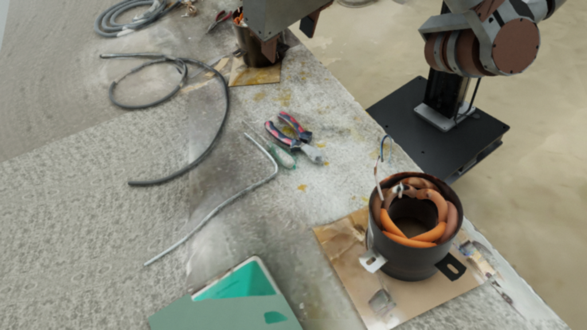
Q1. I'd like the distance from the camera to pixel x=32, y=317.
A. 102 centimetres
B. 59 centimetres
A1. B. 59 centimetres

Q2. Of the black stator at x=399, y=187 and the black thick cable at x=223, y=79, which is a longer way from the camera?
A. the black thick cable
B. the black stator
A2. A. the black thick cable

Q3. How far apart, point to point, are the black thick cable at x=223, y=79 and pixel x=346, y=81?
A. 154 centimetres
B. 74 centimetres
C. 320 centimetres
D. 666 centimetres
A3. A. 154 centimetres

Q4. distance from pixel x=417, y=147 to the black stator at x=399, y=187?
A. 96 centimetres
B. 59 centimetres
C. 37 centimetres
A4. A. 96 centimetres

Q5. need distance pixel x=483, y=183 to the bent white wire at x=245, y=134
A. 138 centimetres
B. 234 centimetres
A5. A. 138 centimetres

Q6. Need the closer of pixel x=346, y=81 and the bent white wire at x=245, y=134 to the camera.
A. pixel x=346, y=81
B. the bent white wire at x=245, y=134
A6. B. the bent white wire at x=245, y=134

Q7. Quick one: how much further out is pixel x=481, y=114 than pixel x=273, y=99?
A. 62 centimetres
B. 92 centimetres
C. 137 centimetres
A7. A. 62 centimetres

